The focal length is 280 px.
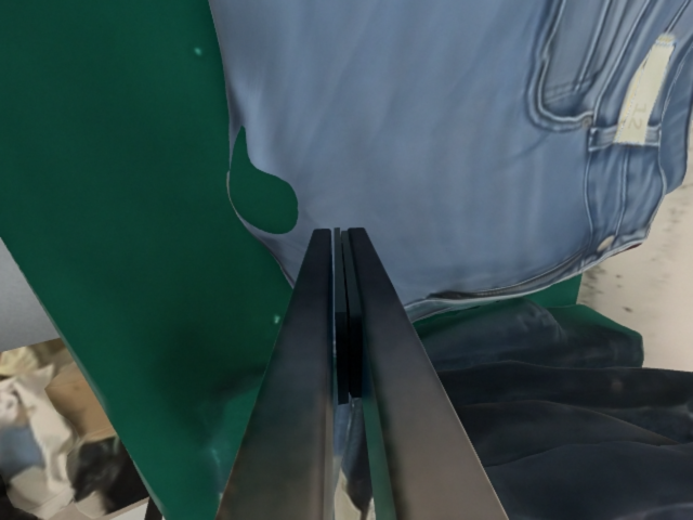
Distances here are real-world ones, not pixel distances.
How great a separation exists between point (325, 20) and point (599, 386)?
0.973ft

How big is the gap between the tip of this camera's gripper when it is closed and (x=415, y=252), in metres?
0.095

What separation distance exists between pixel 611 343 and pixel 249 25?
1.234 feet

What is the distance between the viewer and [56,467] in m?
0.458

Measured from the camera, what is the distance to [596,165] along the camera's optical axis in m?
0.188

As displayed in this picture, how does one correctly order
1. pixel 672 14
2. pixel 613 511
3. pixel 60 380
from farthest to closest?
pixel 60 380
pixel 672 14
pixel 613 511

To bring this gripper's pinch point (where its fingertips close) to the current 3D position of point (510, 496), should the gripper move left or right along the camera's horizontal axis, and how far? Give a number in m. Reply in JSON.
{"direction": "right", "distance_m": 0.074}

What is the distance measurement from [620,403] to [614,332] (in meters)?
0.089

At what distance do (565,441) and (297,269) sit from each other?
177 mm

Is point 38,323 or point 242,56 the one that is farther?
point 38,323

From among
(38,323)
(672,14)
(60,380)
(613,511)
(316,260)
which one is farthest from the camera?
(60,380)

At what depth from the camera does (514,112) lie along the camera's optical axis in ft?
0.507

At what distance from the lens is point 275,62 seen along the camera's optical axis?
0.132 metres

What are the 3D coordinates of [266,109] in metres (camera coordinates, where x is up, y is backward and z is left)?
(0.077, -0.142, 0.041)

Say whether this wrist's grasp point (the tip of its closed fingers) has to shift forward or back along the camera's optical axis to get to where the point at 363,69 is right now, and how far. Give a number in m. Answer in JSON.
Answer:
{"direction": "forward", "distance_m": 0.042}

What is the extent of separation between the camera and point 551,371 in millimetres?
208

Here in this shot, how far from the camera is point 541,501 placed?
0.121 metres

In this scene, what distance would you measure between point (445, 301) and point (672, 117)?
0.210 meters

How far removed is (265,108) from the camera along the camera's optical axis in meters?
0.141

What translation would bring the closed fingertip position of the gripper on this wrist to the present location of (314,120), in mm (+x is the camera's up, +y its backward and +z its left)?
(74, -52, 15)

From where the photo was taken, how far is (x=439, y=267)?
0.604ft

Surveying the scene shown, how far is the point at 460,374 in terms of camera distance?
0.651 feet

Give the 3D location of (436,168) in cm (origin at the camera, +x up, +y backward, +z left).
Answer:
(5.5, -16.5, -5.4)

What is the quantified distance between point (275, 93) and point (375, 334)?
0.143 metres

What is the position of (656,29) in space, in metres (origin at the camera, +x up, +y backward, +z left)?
(0.132, -0.158, -0.178)

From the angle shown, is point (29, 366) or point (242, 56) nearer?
point (242, 56)

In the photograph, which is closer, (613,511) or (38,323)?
(613,511)
